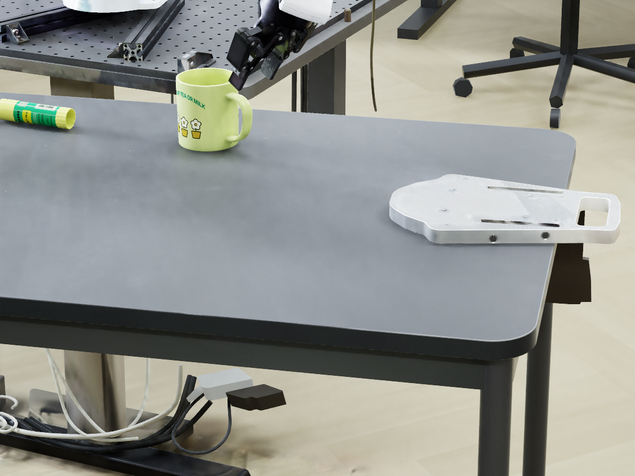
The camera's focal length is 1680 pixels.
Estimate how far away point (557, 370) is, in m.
3.283
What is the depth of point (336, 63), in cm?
365.4
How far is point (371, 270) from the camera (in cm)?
193.5
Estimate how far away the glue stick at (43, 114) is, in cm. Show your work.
Real size ~ 8.9 cm
Edges: (13, 110), (75, 119)
Size in the image = sqrt((75 - 13)**2 + (119 - 110)**2) = 63 px
Distance from the camera = focal length * real size / size in the image = 1680 * 8.9 / 63 = 237.3 cm
